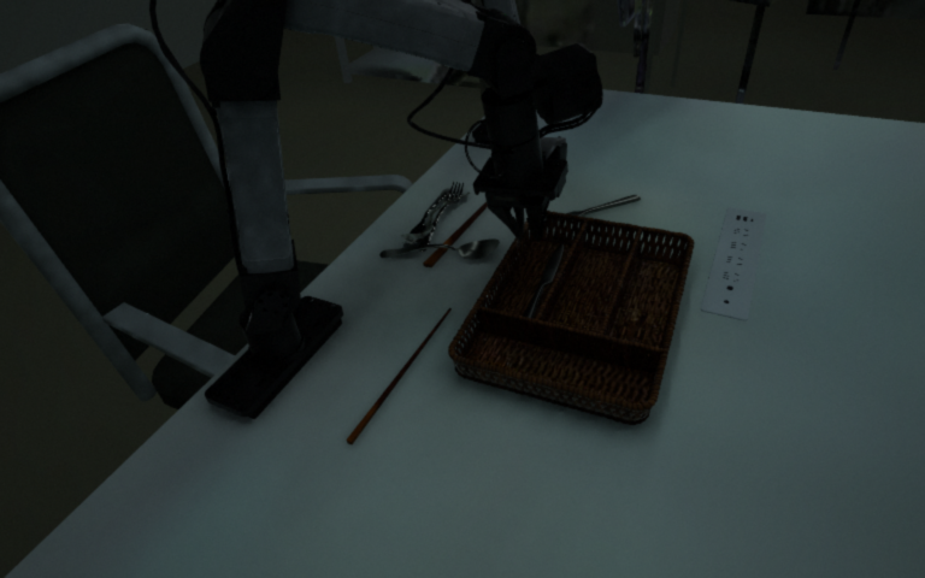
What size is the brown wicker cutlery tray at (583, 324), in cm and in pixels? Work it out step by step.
Real span ~ 24.7 cm
Edge pixels: (485, 287), (673, 333)
Apparent span = sqrt((673 - 485)**2 + (333 - 287)**2) = 194 px
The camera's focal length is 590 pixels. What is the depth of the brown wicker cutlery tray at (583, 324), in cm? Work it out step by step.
Distance = focal length * real span / apparent span = 590 * 24.7 / 194 = 75.1 cm
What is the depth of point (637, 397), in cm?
68.3
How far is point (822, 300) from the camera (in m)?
0.790
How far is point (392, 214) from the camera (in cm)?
103.5
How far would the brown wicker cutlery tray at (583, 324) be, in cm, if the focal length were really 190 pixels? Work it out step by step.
Distance = focal length * real span / apparent span = 190 * 24.7 / 194 = 24.2 cm
